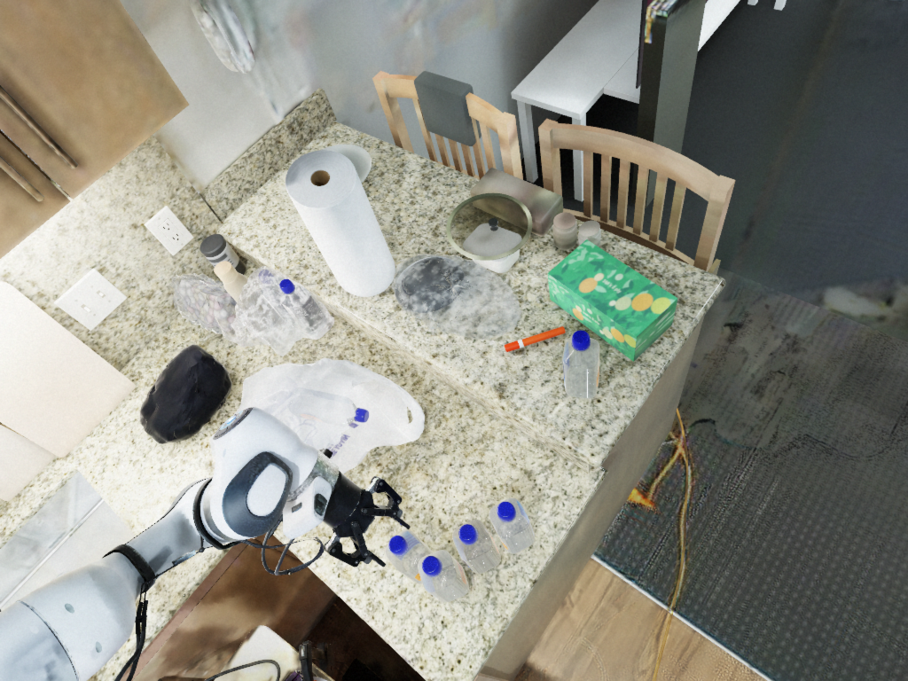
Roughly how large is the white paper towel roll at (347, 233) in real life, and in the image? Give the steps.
True size ≈ 33.7 cm
Endpoints: (307, 153), (378, 294)
Apparent size = sqrt((378 - 307)^2 + (294 - 153)^2) = 158 px
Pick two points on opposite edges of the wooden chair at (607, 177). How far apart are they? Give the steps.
True size ≈ 47.4 cm
Endpoints: (540, 150), (723, 224)
Apparent size = sqrt((723 - 540)^2 + (224 - 150)^2) = 197 px
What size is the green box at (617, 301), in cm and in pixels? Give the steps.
True size ≈ 24.2 cm
Endpoints: (562, 260), (661, 334)
Apparent size = sqrt((661 - 562)^2 + (334 - 260)^2) = 124 px
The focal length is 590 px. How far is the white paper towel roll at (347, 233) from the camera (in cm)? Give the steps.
Depth = focal length * true size / apparent size = 590 * 33.7 / 158 = 125.8 cm
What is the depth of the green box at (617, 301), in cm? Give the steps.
Depth = focal length * true size / apparent size = 590 * 24.2 / 124 = 115.1 cm
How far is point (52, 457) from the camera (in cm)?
143.9
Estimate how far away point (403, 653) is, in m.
1.066
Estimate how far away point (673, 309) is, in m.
1.119
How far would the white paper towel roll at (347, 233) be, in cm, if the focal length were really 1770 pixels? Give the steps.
Depth = focal length * true size / apparent size = 1770 * 33.7 / 158 = 377.5 cm
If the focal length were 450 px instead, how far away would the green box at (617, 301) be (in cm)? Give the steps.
Depth = focal length * true size / apparent size = 450 * 24.2 / 124 = 87.8 cm
